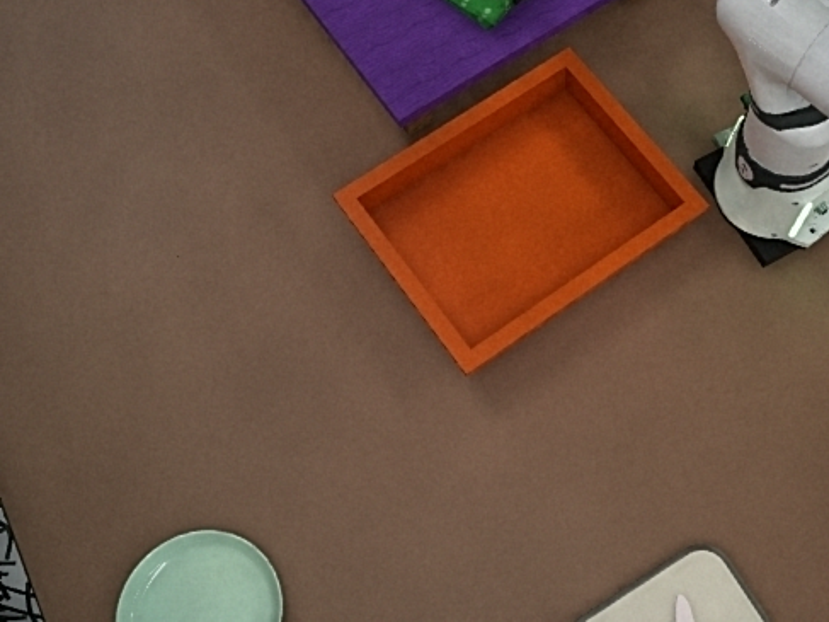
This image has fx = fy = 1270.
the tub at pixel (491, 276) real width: 37 cm
